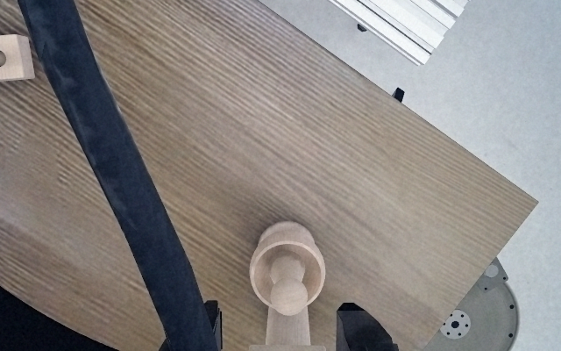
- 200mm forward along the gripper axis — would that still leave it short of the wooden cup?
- No.
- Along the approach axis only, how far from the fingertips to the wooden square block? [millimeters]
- Approximately 141mm.
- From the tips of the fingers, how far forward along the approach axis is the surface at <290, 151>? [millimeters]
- Approximately 155mm.
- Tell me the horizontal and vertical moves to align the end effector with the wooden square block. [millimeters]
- 172mm to the left; 120mm up.
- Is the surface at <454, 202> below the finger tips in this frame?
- No.
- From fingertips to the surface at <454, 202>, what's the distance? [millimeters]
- Approximately 199mm.
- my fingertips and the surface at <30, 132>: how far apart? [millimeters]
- Approximately 243mm.
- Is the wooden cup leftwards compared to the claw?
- Yes.
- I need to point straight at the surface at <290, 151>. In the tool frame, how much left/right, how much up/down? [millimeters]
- 8mm to the right; 52mm up.
